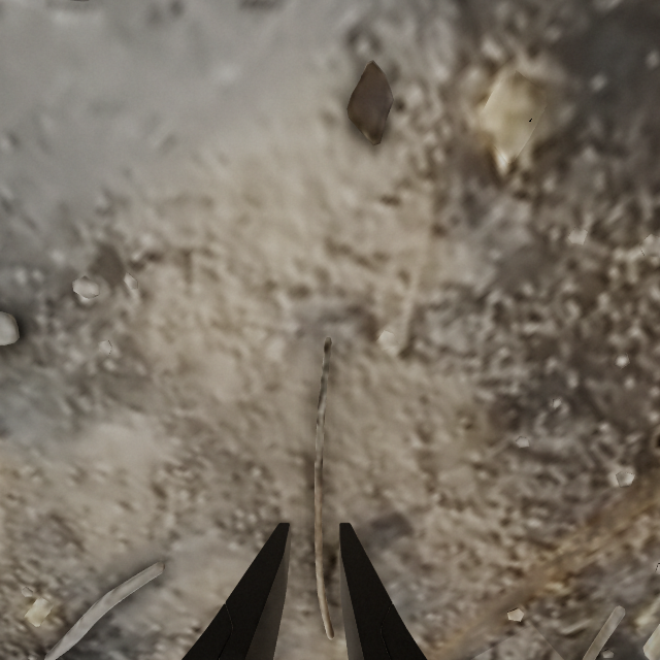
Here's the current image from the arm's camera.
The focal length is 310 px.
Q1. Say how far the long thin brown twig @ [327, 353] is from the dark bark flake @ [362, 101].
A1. 0.081 meters

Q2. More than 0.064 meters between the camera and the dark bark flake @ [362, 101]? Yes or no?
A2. yes

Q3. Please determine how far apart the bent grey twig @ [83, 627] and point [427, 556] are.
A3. 0.157 meters

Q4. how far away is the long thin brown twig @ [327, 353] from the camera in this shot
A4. 0.112 meters

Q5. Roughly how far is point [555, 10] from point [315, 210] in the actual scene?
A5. 0.091 meters

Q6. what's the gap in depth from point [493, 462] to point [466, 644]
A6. 0.023 meters

